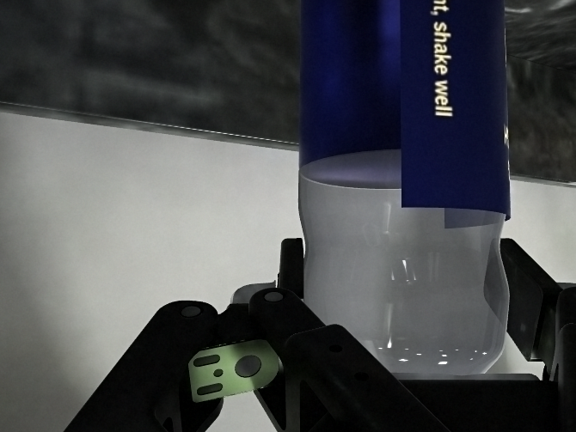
depth to the spot at <301, 391>:
97 mm.
depth to the spot at <490, 93>:
140 mm.
the spot at <293, 395> camera range:
101 mm.
the spot at <370, 33> range from camera:
139 mm.
